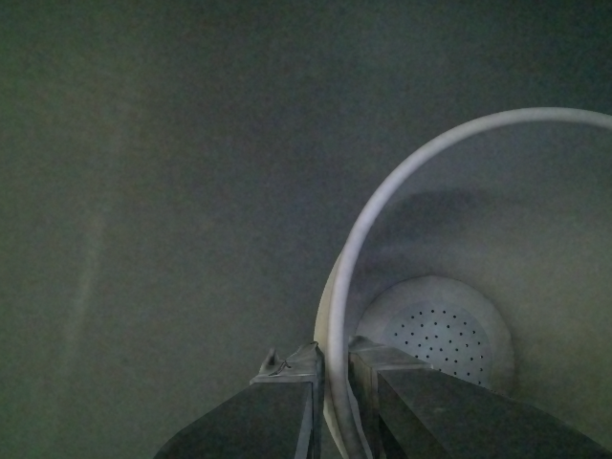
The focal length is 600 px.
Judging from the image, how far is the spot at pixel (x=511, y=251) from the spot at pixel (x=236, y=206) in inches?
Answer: Just about 5.2 in.
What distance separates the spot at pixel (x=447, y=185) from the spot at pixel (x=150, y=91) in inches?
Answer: Best guess: 6.9 in.
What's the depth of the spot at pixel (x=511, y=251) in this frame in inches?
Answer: The camera is 9.2 in from the spot at pixel (x=511, y=251).
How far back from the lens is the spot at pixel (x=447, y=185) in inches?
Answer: Approximately 7.4 in.
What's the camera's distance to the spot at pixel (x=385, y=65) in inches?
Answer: 12.5 in.
